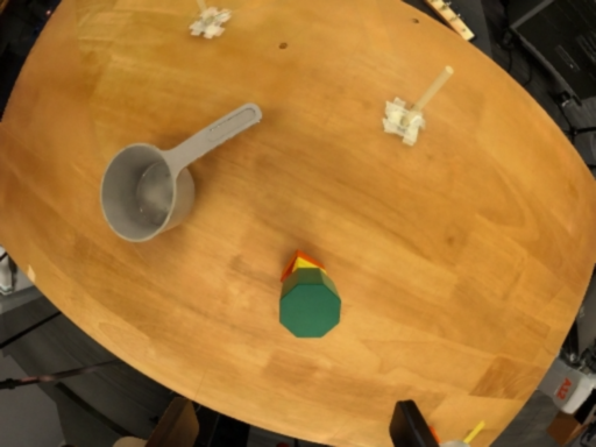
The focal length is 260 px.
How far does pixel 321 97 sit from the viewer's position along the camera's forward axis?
0.242 m

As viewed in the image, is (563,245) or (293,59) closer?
(293,59)

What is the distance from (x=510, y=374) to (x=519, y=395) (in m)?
0.101

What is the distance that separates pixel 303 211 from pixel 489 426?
0.547 meters

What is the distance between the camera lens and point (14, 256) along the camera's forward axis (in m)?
0.254

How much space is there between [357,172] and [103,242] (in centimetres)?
30.7

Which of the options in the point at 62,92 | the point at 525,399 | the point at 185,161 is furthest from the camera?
the point at 525,399

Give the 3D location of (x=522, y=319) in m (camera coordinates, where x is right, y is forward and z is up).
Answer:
(0.339, 0.267, -0.145)

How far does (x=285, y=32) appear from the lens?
234 mm

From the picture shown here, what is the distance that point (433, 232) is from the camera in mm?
254

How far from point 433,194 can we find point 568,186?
0.296 meters

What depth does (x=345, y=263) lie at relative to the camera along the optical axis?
256 mm

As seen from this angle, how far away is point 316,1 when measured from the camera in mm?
230

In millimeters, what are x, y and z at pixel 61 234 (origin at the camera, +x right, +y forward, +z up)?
(-329, 252, -15)

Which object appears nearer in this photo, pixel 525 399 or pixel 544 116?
pixel 544 116

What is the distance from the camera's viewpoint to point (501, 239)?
25.6 cm

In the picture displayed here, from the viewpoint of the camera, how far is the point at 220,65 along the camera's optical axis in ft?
0.779
